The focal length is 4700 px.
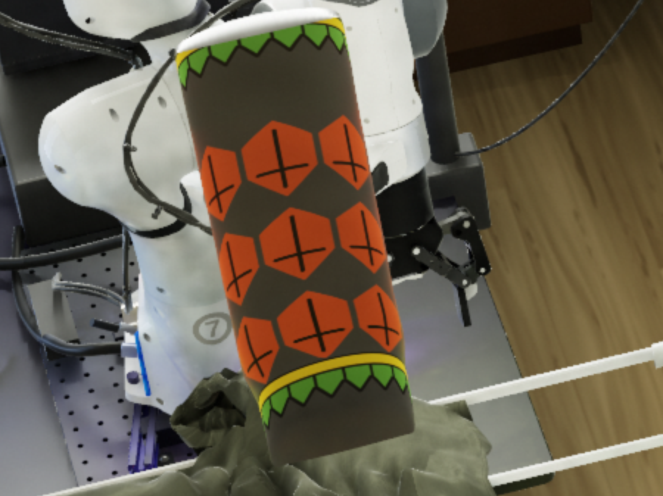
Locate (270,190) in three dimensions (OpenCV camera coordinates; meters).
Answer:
(-0.046, -0.043, 3.513)

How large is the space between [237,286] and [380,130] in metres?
0.52

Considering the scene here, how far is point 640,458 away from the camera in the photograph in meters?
5.69

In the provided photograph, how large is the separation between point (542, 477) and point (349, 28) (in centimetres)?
76.4

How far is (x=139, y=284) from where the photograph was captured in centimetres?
471.9

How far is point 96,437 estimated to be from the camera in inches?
185.61

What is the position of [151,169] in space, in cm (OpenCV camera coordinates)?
(-17.0, -7.4, 444.1)

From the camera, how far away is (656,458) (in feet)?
18.67

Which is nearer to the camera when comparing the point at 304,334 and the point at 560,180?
the point at 304,334

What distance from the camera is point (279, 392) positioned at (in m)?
3.64

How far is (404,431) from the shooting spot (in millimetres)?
3654

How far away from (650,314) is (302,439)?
226.3cm

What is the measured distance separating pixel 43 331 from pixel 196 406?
524 millimetres

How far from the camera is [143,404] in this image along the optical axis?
4.69 m

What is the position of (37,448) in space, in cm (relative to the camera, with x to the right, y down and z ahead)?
(-29.5, 20.1, 473.2)

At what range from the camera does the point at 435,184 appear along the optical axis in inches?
194.04

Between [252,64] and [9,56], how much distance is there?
5.273 ft

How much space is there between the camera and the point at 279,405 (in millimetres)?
3644

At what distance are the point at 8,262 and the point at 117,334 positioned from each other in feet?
0.61
